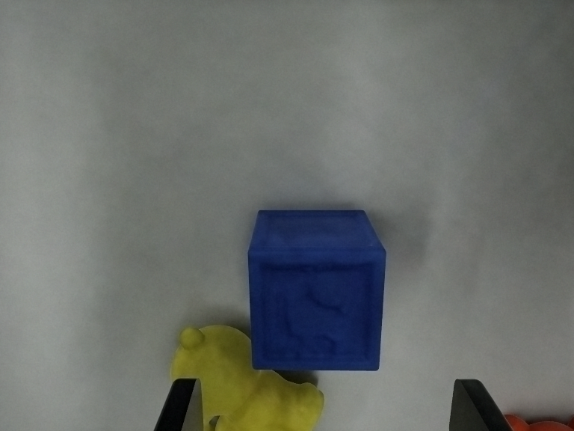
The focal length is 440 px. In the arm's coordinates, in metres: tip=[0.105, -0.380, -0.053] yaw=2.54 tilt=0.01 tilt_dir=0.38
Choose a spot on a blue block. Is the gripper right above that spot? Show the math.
Blue block: pixel (329, 312)
Going straight down, the gripper lands at: (316, 317)
Offset right in the picture ≈ 0.005 m
Offset up in the picture ≈ 0.002 m
Picture right, in the arm's axes = (cos(yaw), sin(yaw)) = (cos(2.54), sin(2.54)) = (-0.824, 0.566)
Picture up, in the arm's axes = (-sin(yaw), cos(yaw)) = (-0.566, -0.824)
Move = offset right · picture right + offset up · picture up = 0.005 · (-0.824, 0.566) + 0.002 · (-0.566, -0.824) = (-0.005, 0.001) m
Goal = tip + move = (0.105, -0.380) + (-0.005, 0.001) = (0.100, -0.379) m
Distance to move = √((-0.005)² + 0.001²) = 0.005 m
Lined up (within 0.02 m)? 0.005 < 0.02, so yes
